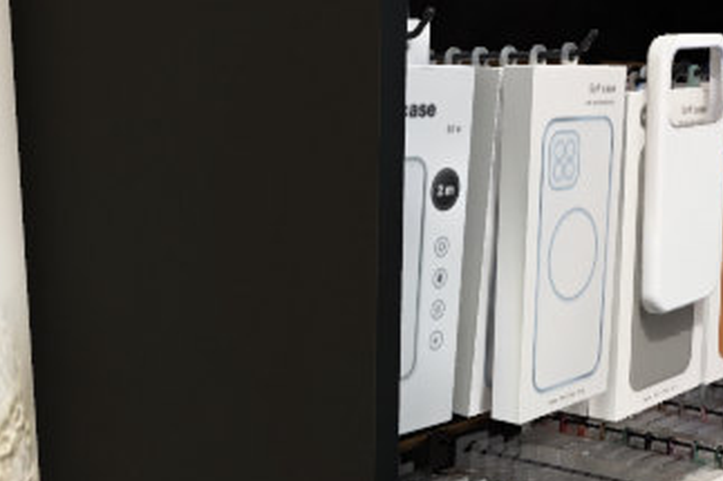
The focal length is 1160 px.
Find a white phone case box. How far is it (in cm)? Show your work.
Position in the image: (540, 291)
Edge pixels: (545, 413), (566, 43)
Apparent size = √((566 - 545)² + (413 - 43)²) = 371 px
Actual size ≈ 18.4 cm
Depth = focal length × actual size / apparent size = 1160 × 18.4 / 371 = 57.5 cm
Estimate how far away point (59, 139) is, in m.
0.577
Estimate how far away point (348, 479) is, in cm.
49.4
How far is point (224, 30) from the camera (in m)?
0.490
